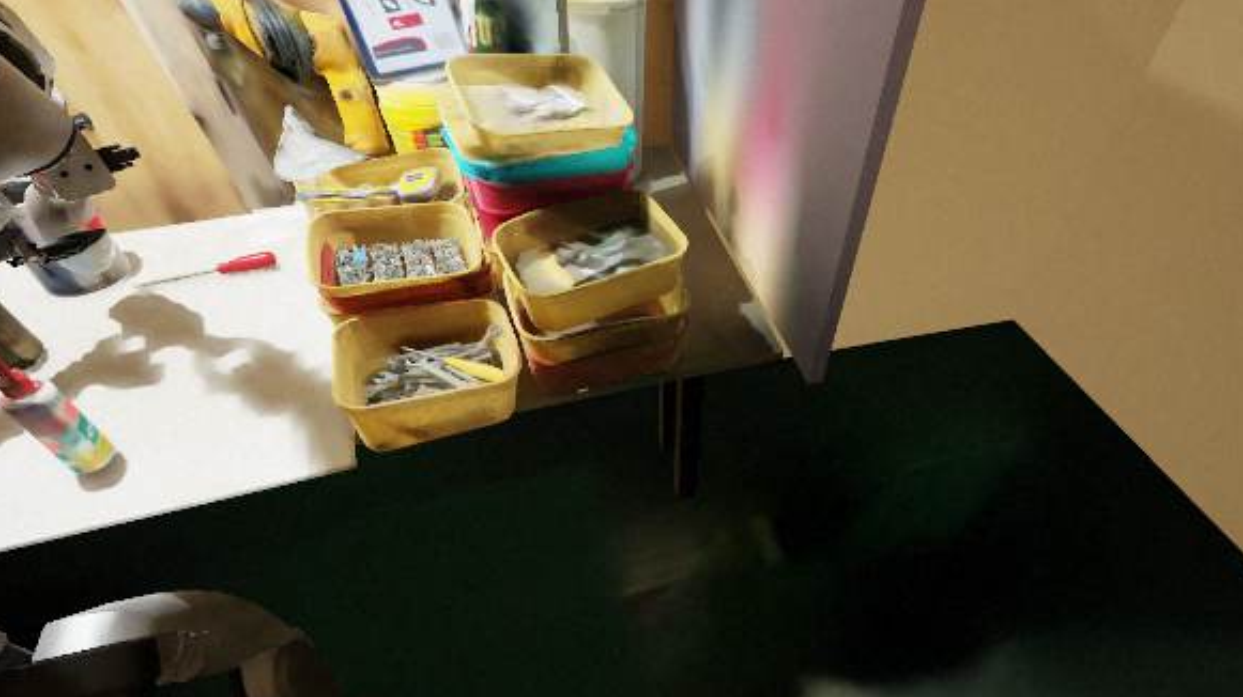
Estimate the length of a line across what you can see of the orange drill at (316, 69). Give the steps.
Actual span ~ 10.6 cm
Endpoints: (289, 81), (354, 53)
Span in the image = sqrt((354 - 289)**2 + (81 - 53)**2) = 71 px
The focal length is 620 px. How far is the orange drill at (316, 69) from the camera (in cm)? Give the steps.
Distance = focal length * actual span / span in the image = 620 * 10.6 / 71 = 92.6 cm
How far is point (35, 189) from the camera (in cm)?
68.0
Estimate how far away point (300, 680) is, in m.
0.904
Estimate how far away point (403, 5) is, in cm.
88.5
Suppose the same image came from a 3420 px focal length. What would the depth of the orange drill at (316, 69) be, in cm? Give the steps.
Distance = focal length * actual span / span in the image = 3420 * 10.6 / 71 = 510.6 cm
